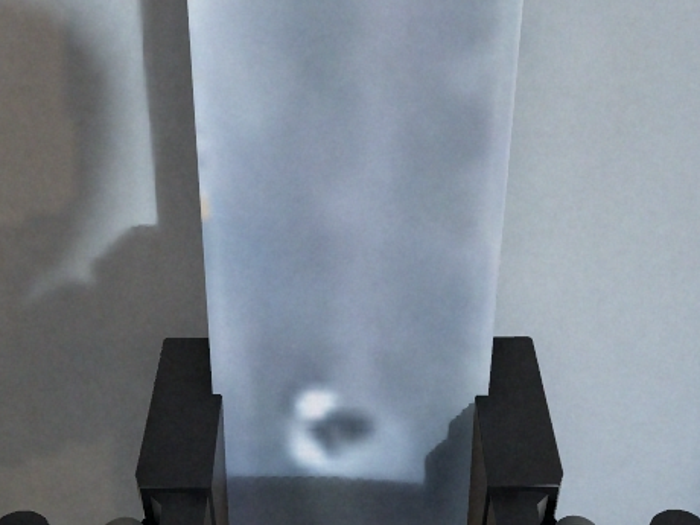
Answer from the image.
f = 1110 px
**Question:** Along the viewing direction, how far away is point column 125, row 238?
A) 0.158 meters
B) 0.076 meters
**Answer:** A)

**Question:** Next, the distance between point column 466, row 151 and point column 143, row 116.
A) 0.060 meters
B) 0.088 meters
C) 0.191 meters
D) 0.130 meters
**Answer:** A)

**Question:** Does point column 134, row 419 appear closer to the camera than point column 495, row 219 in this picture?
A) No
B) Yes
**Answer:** A)

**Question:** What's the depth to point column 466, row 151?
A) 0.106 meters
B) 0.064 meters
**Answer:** A)

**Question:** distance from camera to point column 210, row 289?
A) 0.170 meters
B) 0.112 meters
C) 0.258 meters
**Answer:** B)

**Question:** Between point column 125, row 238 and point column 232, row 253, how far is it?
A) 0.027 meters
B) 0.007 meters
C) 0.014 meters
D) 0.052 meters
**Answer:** D)

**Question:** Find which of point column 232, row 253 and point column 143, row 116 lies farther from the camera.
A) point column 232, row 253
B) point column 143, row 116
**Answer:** B)

